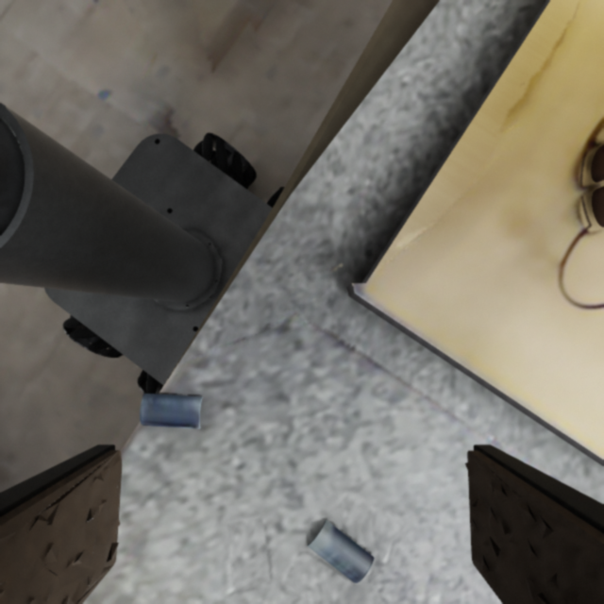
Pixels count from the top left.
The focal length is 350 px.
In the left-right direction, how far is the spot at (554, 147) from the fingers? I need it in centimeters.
Right by 9.2 cm.
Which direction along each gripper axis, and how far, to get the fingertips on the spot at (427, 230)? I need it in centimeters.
Right by 4.7 cm, up by 7.6 cm, forward by 3.9 cm.
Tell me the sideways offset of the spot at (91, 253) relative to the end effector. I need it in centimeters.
Left by 22.3 cm.
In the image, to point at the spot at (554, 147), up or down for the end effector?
Up.
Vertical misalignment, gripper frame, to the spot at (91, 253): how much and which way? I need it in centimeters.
Up by 12.5 cm.
